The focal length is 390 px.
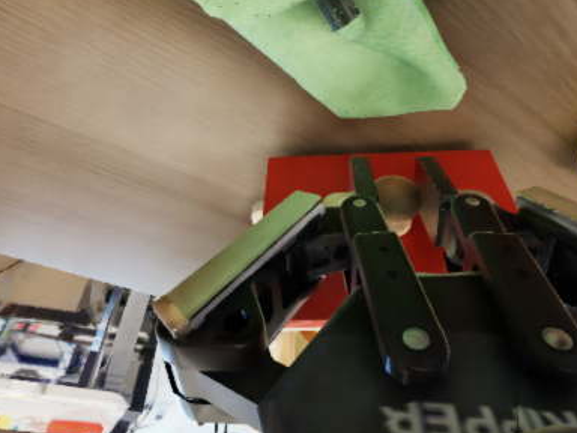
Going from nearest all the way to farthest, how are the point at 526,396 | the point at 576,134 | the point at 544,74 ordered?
the point at 526,396 → the point at 544,74 → the point at 576,134

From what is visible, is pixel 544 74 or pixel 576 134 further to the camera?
pixel 576 134

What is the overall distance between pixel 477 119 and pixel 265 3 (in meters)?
0.131

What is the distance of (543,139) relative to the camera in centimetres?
20.0

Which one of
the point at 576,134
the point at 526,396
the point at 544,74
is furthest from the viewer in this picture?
the point at 576,134

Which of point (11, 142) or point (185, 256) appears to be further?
point (185, 256)

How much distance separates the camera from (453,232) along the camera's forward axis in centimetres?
12.6

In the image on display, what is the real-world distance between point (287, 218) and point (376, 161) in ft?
0.324

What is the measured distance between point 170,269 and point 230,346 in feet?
0.834

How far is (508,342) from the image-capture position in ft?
0.263

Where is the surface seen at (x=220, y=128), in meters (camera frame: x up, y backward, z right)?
(0.047, -0.202, -0.035)

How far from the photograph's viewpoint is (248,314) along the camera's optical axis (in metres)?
0.088

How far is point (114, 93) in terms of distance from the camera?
0.186 m

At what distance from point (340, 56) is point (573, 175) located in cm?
17.2

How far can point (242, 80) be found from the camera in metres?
0.177

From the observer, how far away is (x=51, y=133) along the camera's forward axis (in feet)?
0.683

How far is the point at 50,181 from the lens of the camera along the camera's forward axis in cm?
24.0

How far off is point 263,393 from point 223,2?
0.106 meters

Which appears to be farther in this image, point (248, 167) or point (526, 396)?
point (248, 167)

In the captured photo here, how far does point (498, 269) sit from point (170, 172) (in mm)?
187

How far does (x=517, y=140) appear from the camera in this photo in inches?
7.93

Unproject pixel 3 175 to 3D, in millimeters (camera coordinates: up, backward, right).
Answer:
(26, -237, -166)

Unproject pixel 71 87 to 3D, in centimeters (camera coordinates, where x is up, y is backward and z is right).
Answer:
(6.2, -18.5, -10.2)
